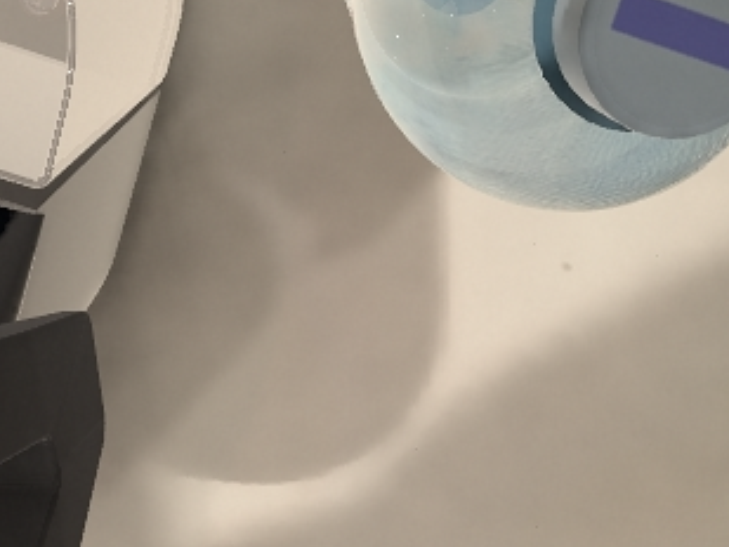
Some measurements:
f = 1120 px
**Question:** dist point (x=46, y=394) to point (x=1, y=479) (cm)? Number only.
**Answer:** 1.0

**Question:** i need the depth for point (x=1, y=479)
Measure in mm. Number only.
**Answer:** 101

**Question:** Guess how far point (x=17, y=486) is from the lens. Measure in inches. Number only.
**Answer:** 4.0

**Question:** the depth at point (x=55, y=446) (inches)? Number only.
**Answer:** 4.0

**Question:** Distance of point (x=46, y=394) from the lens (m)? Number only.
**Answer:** 0.098

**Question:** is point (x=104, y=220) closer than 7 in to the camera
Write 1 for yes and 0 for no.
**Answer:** 0

